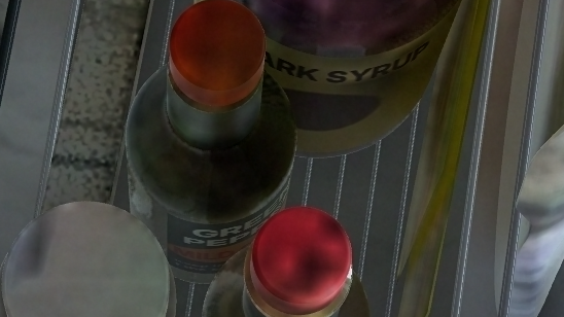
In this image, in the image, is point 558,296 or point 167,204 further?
point 558,296

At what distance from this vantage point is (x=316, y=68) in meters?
0.659

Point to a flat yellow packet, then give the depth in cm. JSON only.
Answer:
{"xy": [436, 143], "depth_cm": 66.5}

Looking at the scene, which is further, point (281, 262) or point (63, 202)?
point (63, 202)

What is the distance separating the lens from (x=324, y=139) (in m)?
0.730

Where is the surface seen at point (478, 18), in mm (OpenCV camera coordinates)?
(54, -39, 644)

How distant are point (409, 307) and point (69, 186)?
0.392ft

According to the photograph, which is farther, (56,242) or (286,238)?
(56,242)

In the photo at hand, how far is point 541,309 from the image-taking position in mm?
755

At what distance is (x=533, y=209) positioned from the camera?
60.7 cm

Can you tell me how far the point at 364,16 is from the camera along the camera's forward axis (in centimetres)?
62.9

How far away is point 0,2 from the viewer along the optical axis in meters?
0.774

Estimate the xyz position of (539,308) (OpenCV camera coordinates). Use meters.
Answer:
(0.081, 0.047, 0.736)

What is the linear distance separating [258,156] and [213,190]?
1.6 cm

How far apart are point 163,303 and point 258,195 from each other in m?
0.040

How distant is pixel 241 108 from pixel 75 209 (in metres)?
0.075

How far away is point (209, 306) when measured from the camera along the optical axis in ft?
2.100

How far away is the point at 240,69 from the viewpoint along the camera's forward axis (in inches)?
22.79
